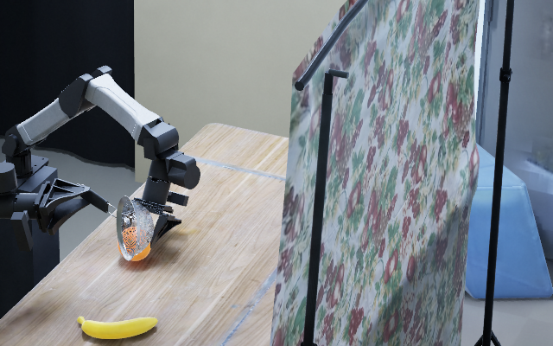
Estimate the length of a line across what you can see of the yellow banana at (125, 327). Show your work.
Actual size ≈ 15.0 cm
Opposite edges: (81, 327), (151, 328)
Apparent size = √((151 - 81)² + (328 - 327)²) = 70 px
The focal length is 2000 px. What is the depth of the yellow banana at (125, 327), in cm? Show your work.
Depth = focal length × actual size / apparent size = 2000 × 15.0 / 70 = 428.6 cm
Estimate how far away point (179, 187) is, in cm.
493.5
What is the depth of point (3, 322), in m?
4.351
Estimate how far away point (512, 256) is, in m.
6.088
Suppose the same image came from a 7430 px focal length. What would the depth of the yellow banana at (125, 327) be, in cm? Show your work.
Depth = focal length × actual size / apparent size = 7430 × 15.0 / 70 = 1592.1 cm
